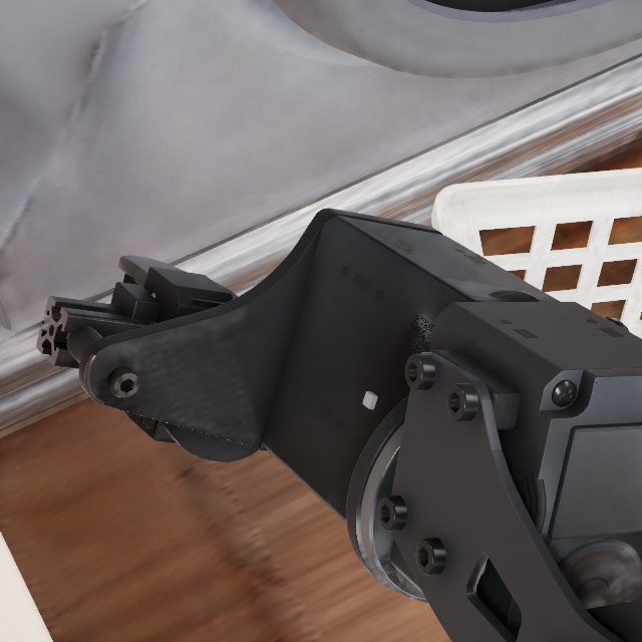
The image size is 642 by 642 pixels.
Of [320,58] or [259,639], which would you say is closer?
[320,58]

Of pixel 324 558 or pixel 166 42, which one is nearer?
pixel 166 42

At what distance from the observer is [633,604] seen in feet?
0.697

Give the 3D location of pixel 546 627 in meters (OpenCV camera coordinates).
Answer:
(0.030, 0.041, 0.221)

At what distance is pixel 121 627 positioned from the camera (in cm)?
46.1

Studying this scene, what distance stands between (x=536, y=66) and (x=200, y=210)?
9.7 centimetres

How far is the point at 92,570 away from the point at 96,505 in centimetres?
1.9

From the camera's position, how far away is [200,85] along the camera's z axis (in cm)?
39.0

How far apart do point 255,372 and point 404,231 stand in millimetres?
37

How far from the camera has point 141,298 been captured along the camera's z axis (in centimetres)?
30.8

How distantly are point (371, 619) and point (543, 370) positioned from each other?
0.802ft

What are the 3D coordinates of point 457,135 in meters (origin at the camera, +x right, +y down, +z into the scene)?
(0.040, -0.054, 0.489)

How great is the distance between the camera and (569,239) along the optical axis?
521mm

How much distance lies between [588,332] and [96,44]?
14.7 cm

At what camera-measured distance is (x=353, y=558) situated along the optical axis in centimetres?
47.3

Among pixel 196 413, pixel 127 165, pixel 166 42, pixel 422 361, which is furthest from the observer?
pixel 127 165

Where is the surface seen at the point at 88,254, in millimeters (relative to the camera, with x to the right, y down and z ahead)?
(-61, -17, 434)

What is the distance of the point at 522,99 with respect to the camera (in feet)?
1.607

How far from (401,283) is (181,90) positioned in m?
0.132

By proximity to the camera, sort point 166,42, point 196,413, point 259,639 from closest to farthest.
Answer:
1. point 196,413
2. point 166,42
3. point 259,639

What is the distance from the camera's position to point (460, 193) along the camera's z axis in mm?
455

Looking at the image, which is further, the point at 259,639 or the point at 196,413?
the point at 259,639

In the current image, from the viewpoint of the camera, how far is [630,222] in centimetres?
52.5
